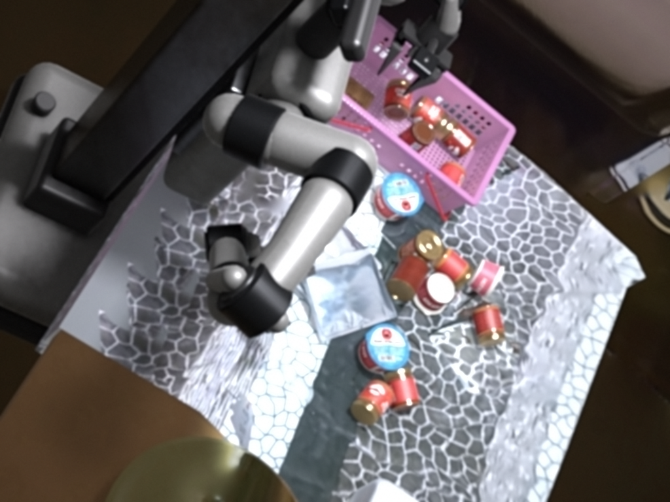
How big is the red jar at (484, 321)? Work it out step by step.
True size ~ 4.8 cm
Edges: (474, 324), (501, 318)
Size in pixels = sqrt((501 - 474)**2 + (324 - 318)**2) = 28 px
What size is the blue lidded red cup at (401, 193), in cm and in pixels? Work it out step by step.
True size ~ 8.5 cm
Edges: (380, 215), (414, 181)
Size in pixels = sqrt((414 - 380)**2 + (215 - 181)**2) = 48 px
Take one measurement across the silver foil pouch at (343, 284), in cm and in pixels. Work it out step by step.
True size ~ 13.1 cm
Edges: (334, 256), (359, 329)
Size in pixels = sqrt((359 - 334)**2 + (329 - 256)**2) = 77 px
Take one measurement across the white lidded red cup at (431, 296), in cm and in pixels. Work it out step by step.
True size ~ 7.3 cm
Edges: (421, 309), (447, 277)
Size in pixels = sqrt((447 - 421)**2 + (309 - 277)**2) = 41 px
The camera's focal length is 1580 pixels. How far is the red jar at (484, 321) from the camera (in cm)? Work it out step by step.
Depth = focal length * true size / size in pixels = 1580 * 4.8 / 28 = 270.9 cm
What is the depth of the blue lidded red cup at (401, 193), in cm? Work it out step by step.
Depth = focal length * true size / size in pixels = 1580 * 8.5 / 48 = 279.8 cm
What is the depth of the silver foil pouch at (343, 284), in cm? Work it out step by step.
Depth = focal length * true size / size in pixels = 1580 * 13.1 / 77 = 268.8 cm
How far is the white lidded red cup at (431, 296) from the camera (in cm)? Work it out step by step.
Depth = focal length * true size / size in pixels = 1580 * 7.3 / 41 = 281.3 cm
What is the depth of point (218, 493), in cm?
242.1
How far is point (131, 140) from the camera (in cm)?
252.2
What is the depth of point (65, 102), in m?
2.84
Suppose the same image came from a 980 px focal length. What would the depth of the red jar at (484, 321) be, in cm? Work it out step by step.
Depth = focal length * true size / size in pixels = 980 * 4.8 / 28 = 168.0 cm
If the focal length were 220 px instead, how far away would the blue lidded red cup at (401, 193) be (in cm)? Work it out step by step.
Depth = focal length * true size / size in pixels = 220 * 8.5 / 48 = 39.0 cm
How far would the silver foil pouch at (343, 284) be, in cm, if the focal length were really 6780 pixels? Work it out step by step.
Depth = focal length * true size / size in pixels = 6780 * 13.1 / 77 = 1153.5 cm
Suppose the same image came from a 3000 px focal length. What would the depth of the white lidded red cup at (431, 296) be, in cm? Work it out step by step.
Depth = focal length * true size / size in pixels = 3000 * 7.3 / 41 = 534.1 cm
